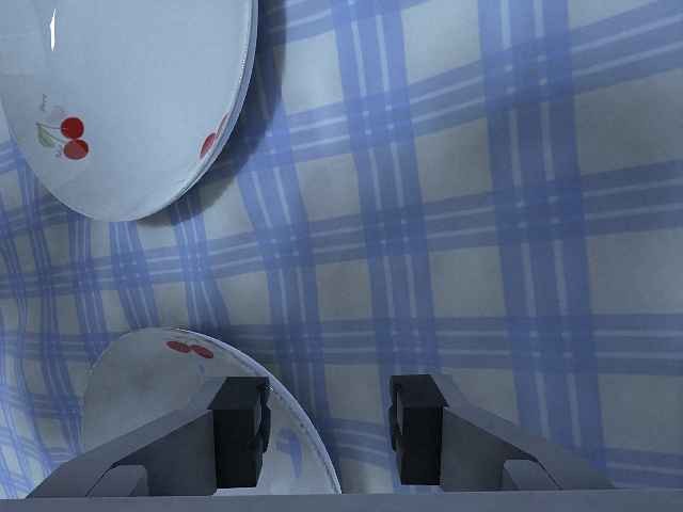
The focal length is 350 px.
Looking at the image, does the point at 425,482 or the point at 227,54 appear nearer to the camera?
the point at 425,482

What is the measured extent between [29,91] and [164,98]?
9.8cm

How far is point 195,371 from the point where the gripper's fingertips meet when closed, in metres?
0.15

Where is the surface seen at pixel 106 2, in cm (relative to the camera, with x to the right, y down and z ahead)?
(-13.5, -14.5, 20.0)

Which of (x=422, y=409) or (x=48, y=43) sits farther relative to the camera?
(x=48, y=43)

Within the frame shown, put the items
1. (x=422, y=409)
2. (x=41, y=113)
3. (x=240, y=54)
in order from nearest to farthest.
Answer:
(x=422, y=409) < (x=240, y=54) < (x=41, y=113)

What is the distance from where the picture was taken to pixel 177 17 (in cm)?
18.2

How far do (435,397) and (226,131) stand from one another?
0.434 feet

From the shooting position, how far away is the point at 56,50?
0.22 meters

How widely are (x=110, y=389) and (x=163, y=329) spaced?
87 mm

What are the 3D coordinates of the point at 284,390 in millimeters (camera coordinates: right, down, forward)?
(-27, 64, 166)

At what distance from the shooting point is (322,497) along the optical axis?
1.52 inches

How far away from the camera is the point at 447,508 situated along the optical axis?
37 mm

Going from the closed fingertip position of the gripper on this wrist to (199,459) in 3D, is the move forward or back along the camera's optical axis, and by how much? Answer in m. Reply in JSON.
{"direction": "back", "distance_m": 0.023}

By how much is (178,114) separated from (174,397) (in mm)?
174

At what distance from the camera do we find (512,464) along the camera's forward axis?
0.174 feet

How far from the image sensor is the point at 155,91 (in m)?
0.20

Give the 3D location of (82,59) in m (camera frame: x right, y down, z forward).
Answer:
(-0.159, -0.121, 0.214)

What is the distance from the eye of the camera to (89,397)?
22.2 cm

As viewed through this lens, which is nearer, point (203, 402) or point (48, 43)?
point (203, 402)

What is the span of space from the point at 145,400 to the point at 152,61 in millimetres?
211

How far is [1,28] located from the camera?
0.21 meters

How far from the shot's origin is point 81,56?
0.21 meters

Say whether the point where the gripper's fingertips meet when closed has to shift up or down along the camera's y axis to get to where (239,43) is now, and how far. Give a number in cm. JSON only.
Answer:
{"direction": "up", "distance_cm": 13.7}

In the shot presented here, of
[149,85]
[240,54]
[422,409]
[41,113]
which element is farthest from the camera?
[41,113]

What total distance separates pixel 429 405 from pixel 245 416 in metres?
0.04

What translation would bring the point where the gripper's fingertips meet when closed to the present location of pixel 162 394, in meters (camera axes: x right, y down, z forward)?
(-0.114, 0.054, 0.139)
